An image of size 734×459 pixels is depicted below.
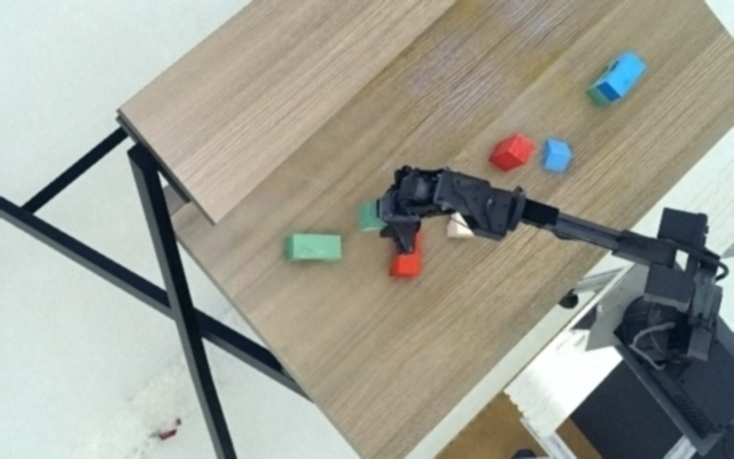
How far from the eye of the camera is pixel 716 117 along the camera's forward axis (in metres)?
2.202

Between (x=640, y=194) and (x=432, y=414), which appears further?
(x=640, y=194)

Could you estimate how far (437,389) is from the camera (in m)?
1.986

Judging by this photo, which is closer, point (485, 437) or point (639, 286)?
point (639, 286)

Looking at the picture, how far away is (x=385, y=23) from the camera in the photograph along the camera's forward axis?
188.7 centimetres

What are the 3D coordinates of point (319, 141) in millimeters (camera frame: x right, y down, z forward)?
(-59, -108, 1979)

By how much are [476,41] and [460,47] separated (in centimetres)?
2.5

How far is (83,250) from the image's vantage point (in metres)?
2.284

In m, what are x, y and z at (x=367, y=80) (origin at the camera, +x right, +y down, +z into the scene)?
(0.001, -0.173, 1.867)

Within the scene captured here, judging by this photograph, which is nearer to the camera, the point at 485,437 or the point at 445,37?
the point at 445,37

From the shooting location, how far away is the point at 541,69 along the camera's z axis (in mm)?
2112

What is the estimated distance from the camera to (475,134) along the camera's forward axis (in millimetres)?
2060

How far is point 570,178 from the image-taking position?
6.898 feet

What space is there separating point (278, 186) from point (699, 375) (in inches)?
23.49

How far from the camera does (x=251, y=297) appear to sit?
191.6cm

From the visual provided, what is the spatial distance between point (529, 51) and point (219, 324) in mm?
540

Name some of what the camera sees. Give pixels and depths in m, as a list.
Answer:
- blue arch block [627,75]: 2.089 m
- green arch block [327,250]: 1.928 m
- red block [507,148]: 2.017 m
- blue triangular block [561,150]: 2.082 m

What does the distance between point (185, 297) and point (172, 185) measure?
0.825 feet
